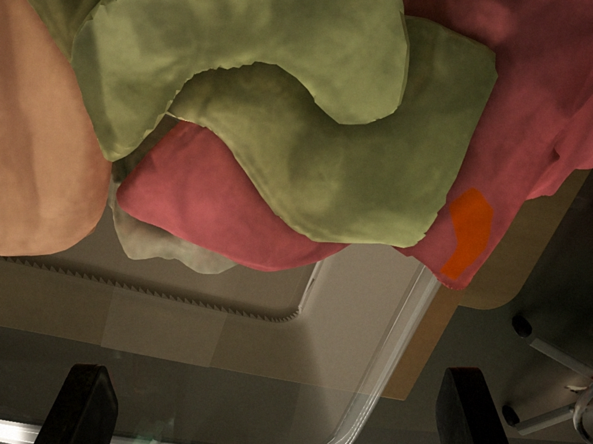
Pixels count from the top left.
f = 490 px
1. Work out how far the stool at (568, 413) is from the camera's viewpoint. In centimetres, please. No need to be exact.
167 centimeters
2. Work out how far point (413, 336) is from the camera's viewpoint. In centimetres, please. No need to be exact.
34 centimeters
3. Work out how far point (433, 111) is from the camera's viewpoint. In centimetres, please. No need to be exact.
15 centimeters
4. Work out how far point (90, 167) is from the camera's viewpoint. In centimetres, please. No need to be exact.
19 centimeters
